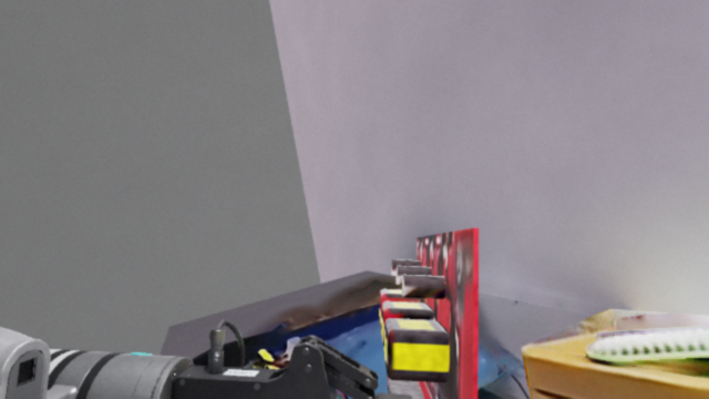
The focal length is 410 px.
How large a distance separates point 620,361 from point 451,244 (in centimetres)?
29.0

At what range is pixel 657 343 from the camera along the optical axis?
377 millimetres

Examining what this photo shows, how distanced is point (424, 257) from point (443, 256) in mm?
71

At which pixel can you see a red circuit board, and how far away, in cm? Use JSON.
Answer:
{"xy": [419, 362], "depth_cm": 19.6}

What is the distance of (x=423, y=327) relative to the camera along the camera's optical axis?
0.210 m

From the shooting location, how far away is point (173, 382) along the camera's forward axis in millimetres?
245

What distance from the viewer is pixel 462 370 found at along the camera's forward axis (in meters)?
0.171

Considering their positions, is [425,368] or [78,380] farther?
[78,380]

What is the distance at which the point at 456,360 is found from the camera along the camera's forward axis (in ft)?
0.596

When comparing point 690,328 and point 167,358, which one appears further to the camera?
point 690,328

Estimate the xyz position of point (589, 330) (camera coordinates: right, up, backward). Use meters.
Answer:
(0.254, -0.142, -0.437)

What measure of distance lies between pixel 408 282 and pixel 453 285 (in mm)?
27

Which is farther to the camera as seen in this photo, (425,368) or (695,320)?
(695,320)

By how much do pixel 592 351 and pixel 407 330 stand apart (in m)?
0.298

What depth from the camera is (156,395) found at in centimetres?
23.1

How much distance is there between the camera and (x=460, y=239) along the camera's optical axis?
184 mm

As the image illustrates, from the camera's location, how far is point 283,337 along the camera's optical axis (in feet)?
3.403

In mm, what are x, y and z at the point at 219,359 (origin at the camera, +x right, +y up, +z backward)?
(-84, -100, -253)
